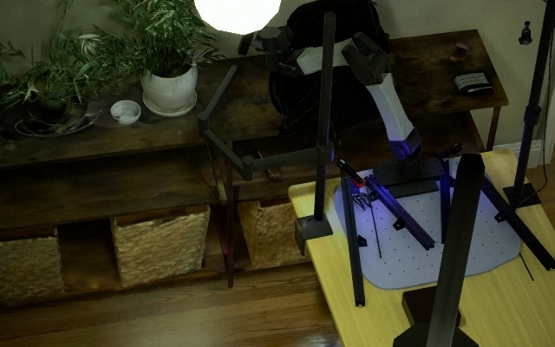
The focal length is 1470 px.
Tell me the distance from the viewpoint to the black wallet at pixel x=466, y=84. Reply in plain English.
Along the camera's viewing axis, the black wallet at pixel x=466, y=84 is 4.64 m out.
Tell me the distance from the viewpoint to the green potted plant at pixel x=162, y=69. Reply in plain English.
Along the camera's viewing axis, the green potted plant at pixel x=162, y=69 is 4.47 m out.
Tell me the distance from the viewpoint to pixel x=356, y=121. Reply in plain English.
Along the camera's viewing axis, pixel x=356, y=121 is 4.51 m out.
Tell me the distance from the viewpoint to pixel x=321, y=16. Reply in plain English.
Along the camera's viewing axis, pixel x=321, y=16 is 4.25 m out.
Tell me the distance from the viewpoint to pixel x=312, y=78. Reply in plain English.
Along the camera's viewing axis, pixel x=312, y=78 is 4.41 m out.
Tell me the distance from the viewpoint to pixel x=473, y=233. Reply in plain English.
Along the camera's viewing axis, pixel x=473, y=233 is 4.07 m out.
